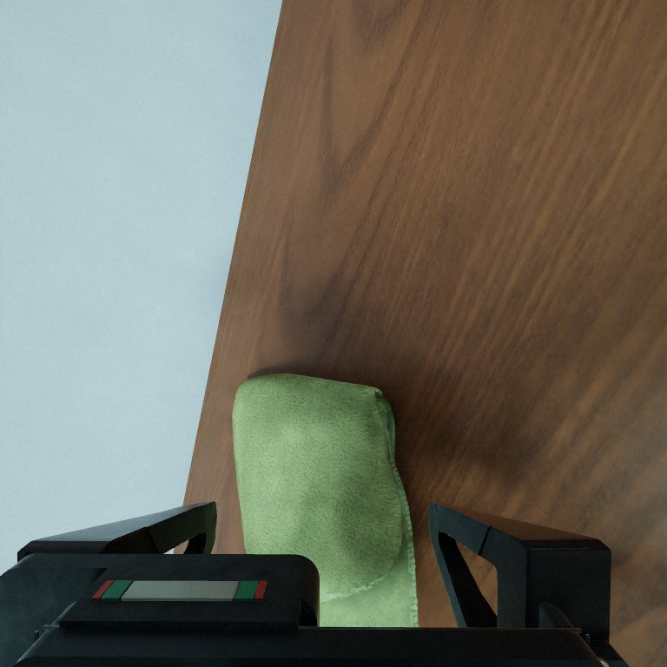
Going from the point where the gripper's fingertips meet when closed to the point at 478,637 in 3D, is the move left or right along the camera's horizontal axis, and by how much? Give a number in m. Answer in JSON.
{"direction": "right", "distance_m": 0.030}

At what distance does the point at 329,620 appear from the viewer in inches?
9.10

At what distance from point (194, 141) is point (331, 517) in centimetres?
28.4

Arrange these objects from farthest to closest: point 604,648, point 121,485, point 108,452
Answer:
point 121,485 > point 108,452 > point 604,648

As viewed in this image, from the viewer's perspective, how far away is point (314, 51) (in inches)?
10.59

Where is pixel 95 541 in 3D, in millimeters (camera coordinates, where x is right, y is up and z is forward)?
(-59, -51, 92)

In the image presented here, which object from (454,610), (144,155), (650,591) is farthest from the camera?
(144,155)

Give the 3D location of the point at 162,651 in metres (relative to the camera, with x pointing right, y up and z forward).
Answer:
(-0.029, -0.054, 0.063)

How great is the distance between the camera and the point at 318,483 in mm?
226

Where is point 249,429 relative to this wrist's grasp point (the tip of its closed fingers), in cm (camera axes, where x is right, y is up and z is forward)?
(-5.9, 1.0, 12.2)

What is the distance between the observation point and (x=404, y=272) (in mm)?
226

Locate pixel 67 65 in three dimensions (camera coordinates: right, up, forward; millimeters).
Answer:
(-157, 158, 220)

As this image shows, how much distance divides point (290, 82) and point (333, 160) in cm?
8.3

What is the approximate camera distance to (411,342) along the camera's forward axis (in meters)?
0.225

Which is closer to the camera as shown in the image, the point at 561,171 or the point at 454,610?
the point at 454,610

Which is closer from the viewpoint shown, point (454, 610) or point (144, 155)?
point (454, 610)

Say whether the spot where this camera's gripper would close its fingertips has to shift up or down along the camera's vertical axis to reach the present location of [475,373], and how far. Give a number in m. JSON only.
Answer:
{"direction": "up", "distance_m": 0.062}

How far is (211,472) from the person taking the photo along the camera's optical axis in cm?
37.9

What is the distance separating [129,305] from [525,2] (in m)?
0.313

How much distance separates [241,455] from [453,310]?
0.636 ft

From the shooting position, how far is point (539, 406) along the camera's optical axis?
18.0cm

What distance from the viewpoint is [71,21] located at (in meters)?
0.214

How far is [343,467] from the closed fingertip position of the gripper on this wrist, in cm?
5.4

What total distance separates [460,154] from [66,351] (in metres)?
0.300

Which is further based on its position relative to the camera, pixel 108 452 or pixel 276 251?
pixel 108 452

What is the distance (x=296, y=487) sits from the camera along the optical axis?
23.7cm

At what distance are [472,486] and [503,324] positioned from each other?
90mm
